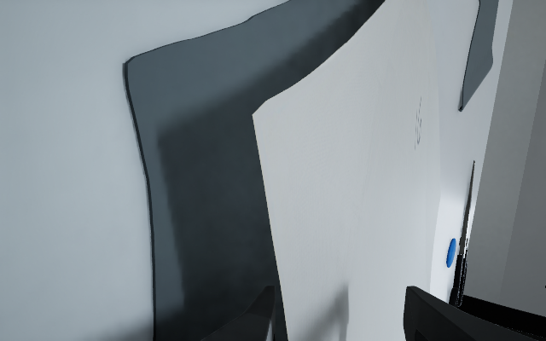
Need to know the nearer one: the black handled scissors near (461, 266) or point (323, 244).
Answer: point (323, 244)
How far away from the viewer does point (201, 60) sit, in millimetres?
Answer: 154
Is point (206, 232) in front of point (453, 242), as seen from the camera? Reply YES or NO.
Answer: YES
